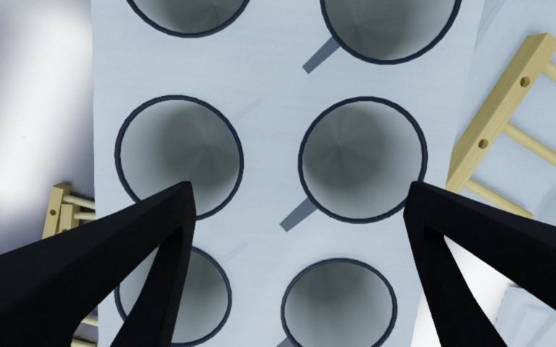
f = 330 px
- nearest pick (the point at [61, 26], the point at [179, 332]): the point at [179, 332]
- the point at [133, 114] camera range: 0.127 m
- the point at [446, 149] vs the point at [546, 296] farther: the point at [446, 149]
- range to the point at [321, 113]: 0.127 m
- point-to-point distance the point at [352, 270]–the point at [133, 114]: 0.144 m
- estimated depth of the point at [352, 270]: 0.194 m
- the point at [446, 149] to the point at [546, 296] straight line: 0.089 m
